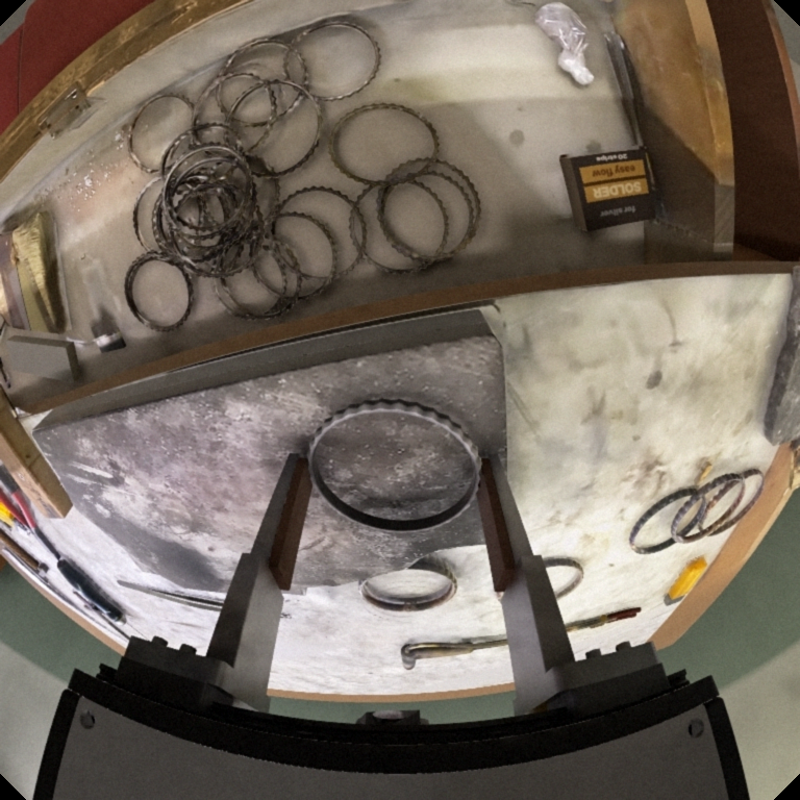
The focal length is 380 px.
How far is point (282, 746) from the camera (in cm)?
4.4
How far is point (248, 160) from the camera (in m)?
0.213
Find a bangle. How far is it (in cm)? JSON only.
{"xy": [357, 209], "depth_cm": 22.8}
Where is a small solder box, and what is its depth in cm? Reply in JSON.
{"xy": [601, 180], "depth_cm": 20.0}
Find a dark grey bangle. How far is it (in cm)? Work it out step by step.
Position in the image: (377, 523)
Opposite edges: (310, 449), (479, 482)
Size in pixels = √((479 - 310)² + (482 - 449)²) = 172 px
True size ≈ 6.0 cm
Distance = focal length · true size / size in pixels = 380 · 6.0 / 172 = 13.3 cm
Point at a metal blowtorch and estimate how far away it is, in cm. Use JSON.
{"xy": [450, 648], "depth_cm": 28.5}
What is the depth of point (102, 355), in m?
0.294
